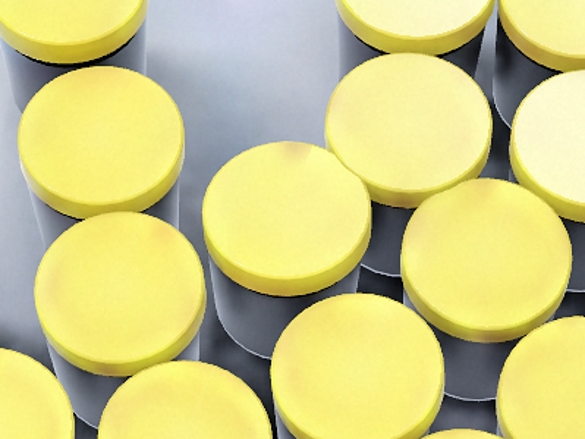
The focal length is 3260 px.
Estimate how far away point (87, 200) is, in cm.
61.7
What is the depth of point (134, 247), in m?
0.61
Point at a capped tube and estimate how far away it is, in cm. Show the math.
Position in the image: (113, 115)
Edge pixels: (20, 167), (184, 140)
Apparent span = √((184 − 20)² + (167 − 140)²) = 166 px
Real span ≈ 3.2 cm
Distance from the camera = focal length × real span ÷ apparent span = 3260 × 3.2 ÷ 166 = 62.8 cm
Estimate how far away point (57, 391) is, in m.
0.60
